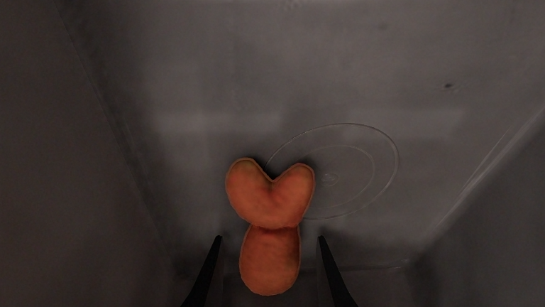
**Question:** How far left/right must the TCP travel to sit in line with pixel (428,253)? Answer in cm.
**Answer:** 9.3 cm right

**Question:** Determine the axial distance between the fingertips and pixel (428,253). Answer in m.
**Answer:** 0.013 m

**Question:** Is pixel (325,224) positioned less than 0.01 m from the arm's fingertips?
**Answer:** nope

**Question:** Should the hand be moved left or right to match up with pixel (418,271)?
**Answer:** right

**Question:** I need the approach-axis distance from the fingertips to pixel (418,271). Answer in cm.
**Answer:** 1.3 cm

